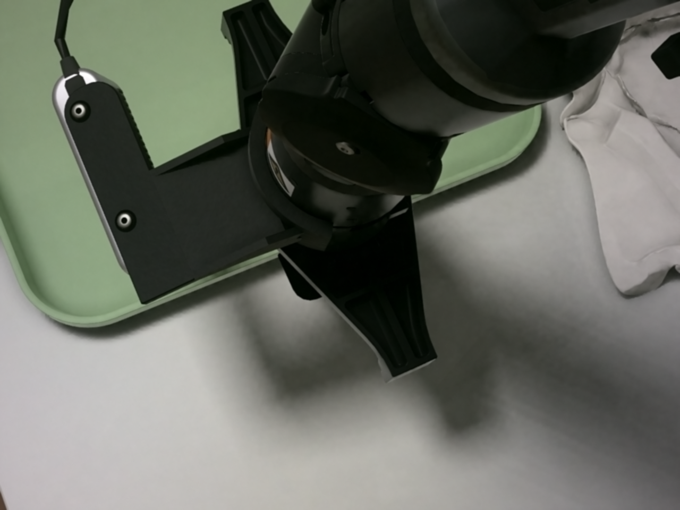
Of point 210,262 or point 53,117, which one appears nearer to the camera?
point 210,262

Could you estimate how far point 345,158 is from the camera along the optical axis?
42.5 centimetres

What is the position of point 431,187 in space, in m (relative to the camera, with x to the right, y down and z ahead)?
(0.027, -0.020, 0.422)

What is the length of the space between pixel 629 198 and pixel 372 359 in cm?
14.4

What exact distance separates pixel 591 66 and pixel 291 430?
1.054ft

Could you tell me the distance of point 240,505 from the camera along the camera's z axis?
61.6 centimetres

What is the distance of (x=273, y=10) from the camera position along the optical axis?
583mm

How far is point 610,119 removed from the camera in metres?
0.694

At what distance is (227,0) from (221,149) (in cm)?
21.8

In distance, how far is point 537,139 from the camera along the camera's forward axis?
696 millimetres

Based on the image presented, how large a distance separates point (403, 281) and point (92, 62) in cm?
22.7

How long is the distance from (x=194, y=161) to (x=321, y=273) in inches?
2.98

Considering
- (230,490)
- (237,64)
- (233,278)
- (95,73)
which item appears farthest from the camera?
(233,278)

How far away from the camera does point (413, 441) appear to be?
630mm

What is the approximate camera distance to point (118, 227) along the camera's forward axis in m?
0.524

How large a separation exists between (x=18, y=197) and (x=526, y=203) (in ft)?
0.790

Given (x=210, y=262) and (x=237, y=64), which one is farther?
(x=237, y=64)

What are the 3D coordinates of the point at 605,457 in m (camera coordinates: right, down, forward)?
(0.117, 0.089, 0.629)

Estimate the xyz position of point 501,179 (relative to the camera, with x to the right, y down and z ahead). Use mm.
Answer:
(78, -36, 687)

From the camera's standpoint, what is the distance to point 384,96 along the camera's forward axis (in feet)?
1.245

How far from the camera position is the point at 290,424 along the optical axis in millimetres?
632

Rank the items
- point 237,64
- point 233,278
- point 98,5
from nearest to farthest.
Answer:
point 237,64
point 233,278
point 98,5

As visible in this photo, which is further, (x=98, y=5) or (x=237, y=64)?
(x=98, y=5)
